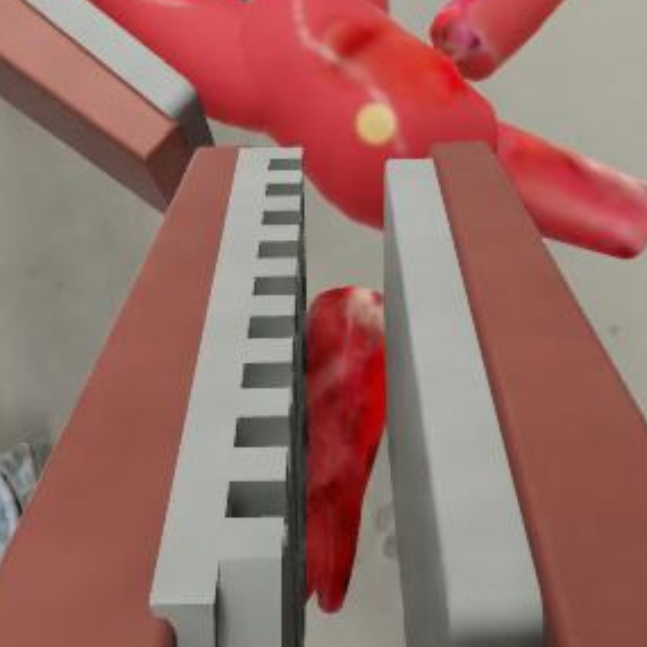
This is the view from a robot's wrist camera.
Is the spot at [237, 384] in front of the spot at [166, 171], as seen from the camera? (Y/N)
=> Y
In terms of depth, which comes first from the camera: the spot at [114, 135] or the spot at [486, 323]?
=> spot at [486, 323]
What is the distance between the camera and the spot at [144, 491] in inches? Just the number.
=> 1.5
